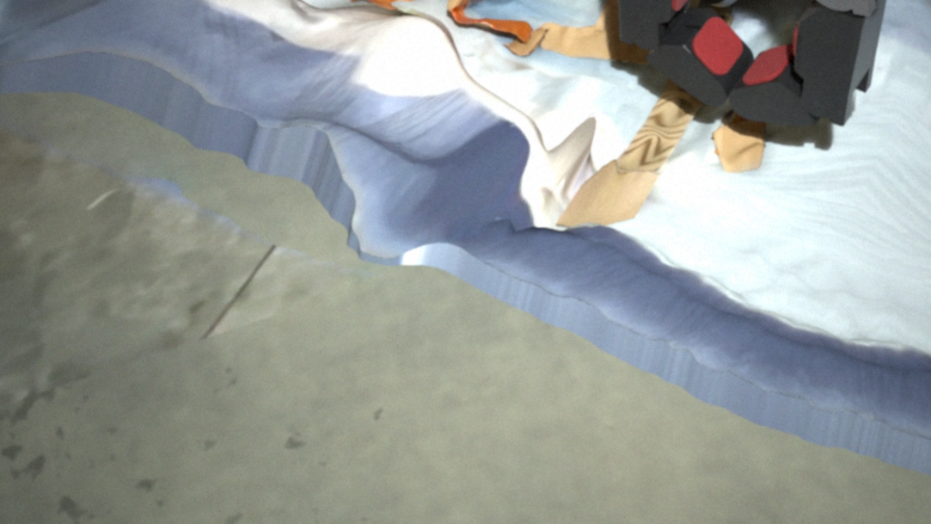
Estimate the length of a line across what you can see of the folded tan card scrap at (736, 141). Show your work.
Physical span ≈ 3.7 cm
Opposite edges: (711, 136), (764, 148)
Apparent span = sqrt((764 - 711)^2 + (148 - 136)^2) = 54 px
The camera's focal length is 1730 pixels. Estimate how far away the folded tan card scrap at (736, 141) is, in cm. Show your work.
Distance from the camera = focal length * physical span / apparent span = 1730 * 3.7 / 54 = 118.5 cm
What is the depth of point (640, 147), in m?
1.128
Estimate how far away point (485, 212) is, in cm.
110.4
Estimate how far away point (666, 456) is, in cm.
99.9
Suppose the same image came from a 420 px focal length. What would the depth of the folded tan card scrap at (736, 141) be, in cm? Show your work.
Distance from the camera = focal length * physical span / apparent span = 420 * 3.7 / 54 = 28.8 cm
